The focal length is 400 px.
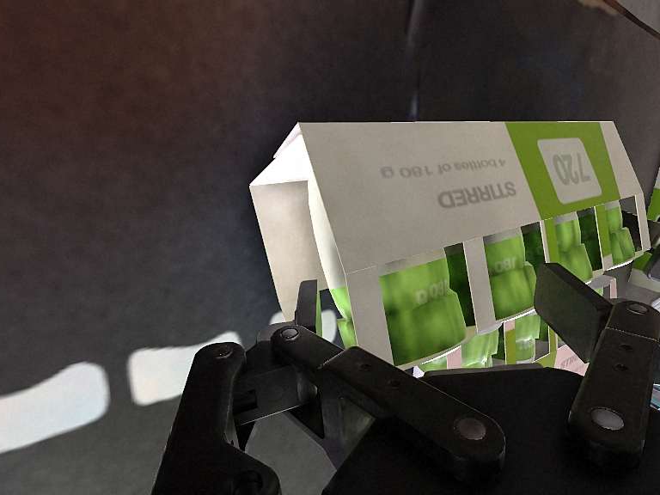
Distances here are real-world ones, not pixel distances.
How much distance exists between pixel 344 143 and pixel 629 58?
0.406 metres

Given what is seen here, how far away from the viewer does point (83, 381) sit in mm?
173

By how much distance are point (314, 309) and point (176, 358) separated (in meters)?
0.099

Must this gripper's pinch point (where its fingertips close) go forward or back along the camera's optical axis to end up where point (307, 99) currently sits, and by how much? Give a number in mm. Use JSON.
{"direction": "forward", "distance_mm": 26}

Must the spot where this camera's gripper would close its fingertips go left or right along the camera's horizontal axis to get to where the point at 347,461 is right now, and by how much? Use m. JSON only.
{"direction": "left", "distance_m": 0.036}

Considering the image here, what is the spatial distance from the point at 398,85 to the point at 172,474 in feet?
0.715

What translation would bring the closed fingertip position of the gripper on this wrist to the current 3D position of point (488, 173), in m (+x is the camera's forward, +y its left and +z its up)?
(0.021, -0.039, 0.050)

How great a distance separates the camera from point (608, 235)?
24.8 cm

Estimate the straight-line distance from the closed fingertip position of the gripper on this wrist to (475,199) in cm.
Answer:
4.6

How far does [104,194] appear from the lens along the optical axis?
159mm

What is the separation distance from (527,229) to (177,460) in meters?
0.213

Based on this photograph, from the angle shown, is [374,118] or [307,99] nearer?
[307,99]

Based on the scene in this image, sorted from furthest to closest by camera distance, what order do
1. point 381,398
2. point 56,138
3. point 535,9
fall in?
point 535,9, point 56,138, point 381,398

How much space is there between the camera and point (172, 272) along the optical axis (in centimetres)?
18.2

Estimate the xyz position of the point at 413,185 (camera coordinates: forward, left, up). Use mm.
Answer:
(165, -35, 26)

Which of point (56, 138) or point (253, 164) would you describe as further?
point (253, 164)

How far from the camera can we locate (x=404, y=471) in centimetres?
7.3

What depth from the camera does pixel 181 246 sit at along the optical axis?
18.2cm

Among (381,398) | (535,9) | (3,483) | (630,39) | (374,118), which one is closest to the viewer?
(381,398)

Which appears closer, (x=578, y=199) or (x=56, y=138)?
(x=56, y=138)

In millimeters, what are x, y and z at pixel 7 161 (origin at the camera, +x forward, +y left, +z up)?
(139, 111, 30)

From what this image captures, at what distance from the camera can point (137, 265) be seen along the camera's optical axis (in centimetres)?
17.3

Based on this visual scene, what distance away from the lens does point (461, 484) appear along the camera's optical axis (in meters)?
0.070

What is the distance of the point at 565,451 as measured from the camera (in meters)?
0.074

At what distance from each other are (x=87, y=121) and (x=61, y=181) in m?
0.024

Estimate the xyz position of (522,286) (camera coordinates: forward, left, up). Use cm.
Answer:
(19.2, -9.5, -1.9)

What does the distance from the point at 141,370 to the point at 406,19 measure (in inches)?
9.01
